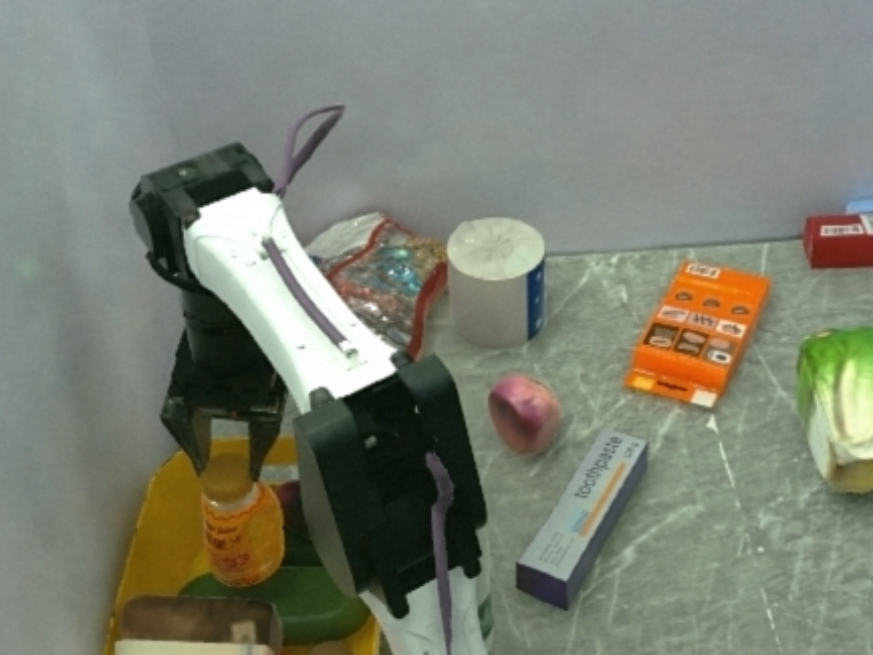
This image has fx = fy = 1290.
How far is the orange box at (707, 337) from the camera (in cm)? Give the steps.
Actual size ≈ 10.6 cm
Edges: (654, 314), (745, 353)
Size in the image = √((745 - 654)² + (353 - 314)²) = 99 px
Depth = focal length × actual size / size in the image = 1290 × 10.6 / 99 = 138.1 cm
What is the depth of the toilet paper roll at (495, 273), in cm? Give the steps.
Actual size ≈ 14.5 cm
Edges: (495, 218), (495, 350)
Size in the image = 350 - 218 = 132 px
Depth = focal length × actual size / size in the image = 1290 × 14.5 / 132 = 141.7 cm
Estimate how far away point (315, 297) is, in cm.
76.0
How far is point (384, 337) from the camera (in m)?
1.369
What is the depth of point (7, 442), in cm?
81.1
